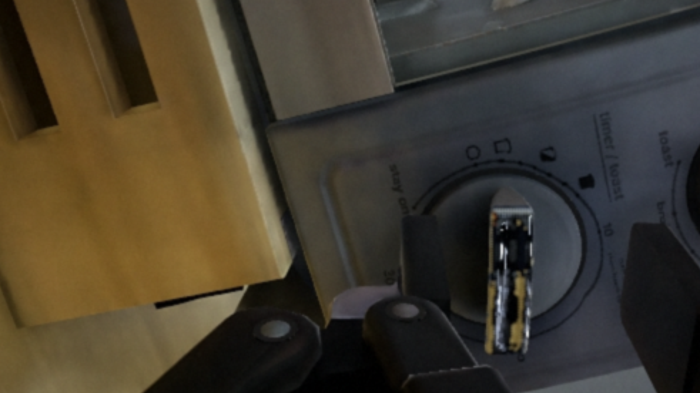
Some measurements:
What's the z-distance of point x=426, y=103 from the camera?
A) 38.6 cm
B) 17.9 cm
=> B)
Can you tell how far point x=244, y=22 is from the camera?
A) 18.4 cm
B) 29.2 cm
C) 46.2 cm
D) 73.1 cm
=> A)
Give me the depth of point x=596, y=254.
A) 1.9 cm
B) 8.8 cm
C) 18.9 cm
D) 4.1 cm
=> C)
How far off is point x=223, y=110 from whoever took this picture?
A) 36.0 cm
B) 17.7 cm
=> B)
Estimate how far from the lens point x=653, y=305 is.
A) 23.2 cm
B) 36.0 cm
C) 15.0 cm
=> C)
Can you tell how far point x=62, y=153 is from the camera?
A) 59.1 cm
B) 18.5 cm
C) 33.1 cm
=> B)
